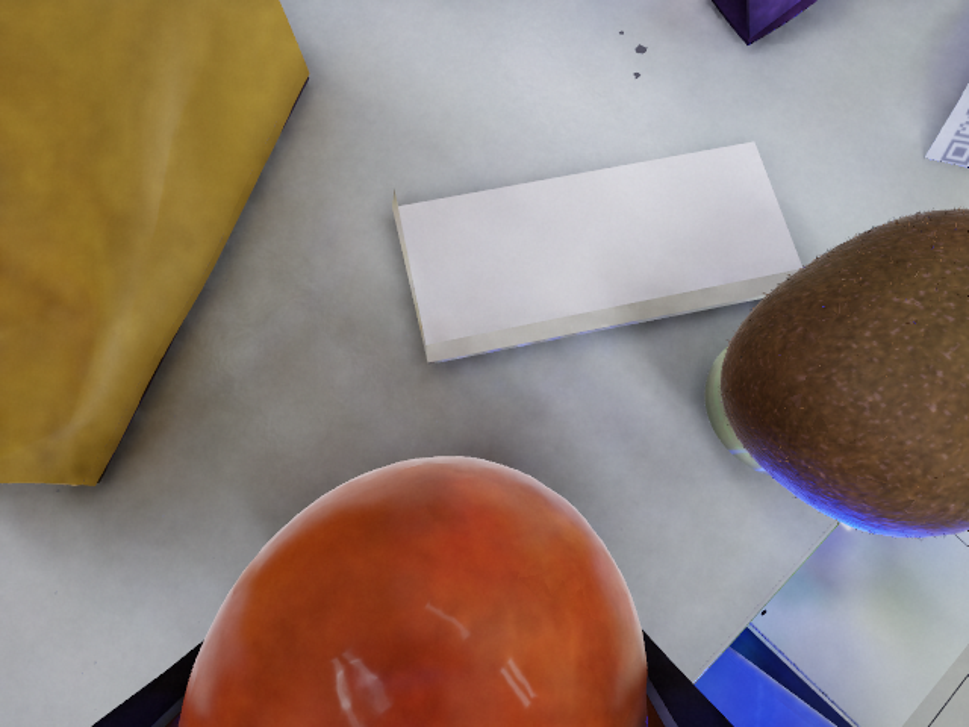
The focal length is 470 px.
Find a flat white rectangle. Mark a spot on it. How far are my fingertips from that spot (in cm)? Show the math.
Where the fingertips would meet: at (433, 628), depth ≈ 9.5 cm
Flat white rectangle: at (682, 208), depth ≈ 15.3 cm
Forward = object depth − fingertip depth = 15.3 − 9.5 = 5.8 cm
Right of the fingertips ≈ 7.4 cm
Down from the fingertips ≈ -10.4 cm
Distance = √(forward² + right² + down²) = √(5.8² + 7.4² + (-10.4)²) = 14.0 cm
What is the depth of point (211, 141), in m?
0.132
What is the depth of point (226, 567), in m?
0.134
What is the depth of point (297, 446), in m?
0.141
